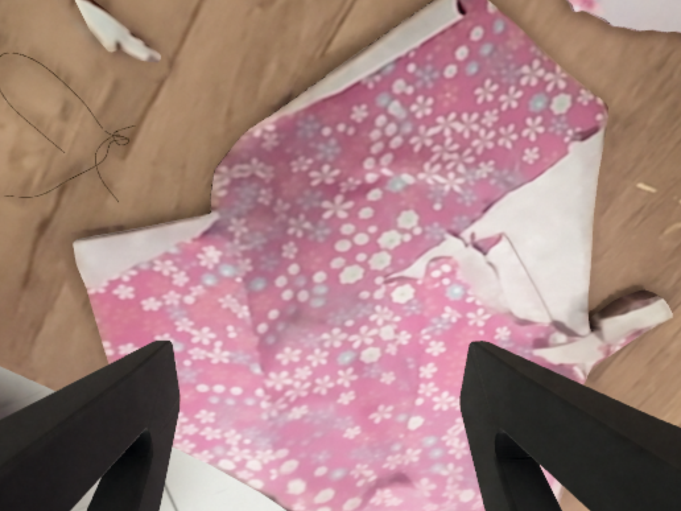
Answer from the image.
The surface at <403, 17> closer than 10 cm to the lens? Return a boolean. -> false
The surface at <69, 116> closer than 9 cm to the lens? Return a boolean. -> false
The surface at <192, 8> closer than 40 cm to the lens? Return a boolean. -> true
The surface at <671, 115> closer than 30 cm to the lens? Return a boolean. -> true
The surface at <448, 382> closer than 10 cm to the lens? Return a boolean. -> false
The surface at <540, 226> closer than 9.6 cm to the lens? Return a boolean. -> false
